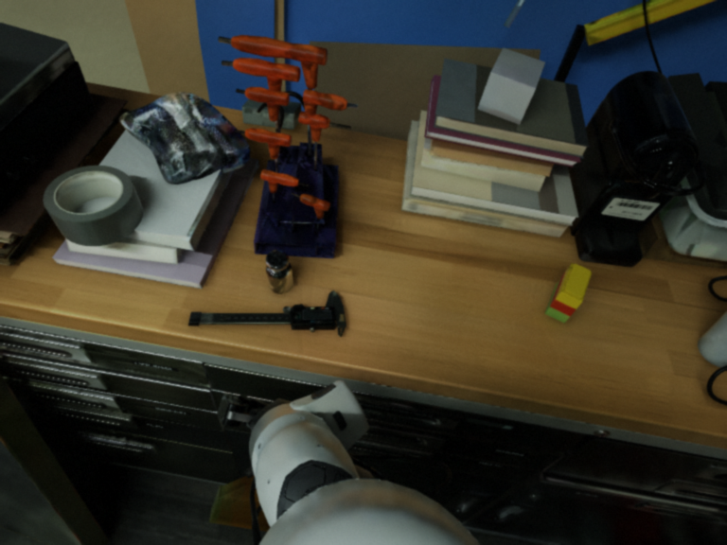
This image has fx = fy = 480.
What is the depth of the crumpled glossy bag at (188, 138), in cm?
67.8
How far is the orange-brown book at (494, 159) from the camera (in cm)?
77.4
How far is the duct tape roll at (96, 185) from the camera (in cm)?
65.1
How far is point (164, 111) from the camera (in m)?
0.699
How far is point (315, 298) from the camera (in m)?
0.698
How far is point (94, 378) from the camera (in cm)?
77.6
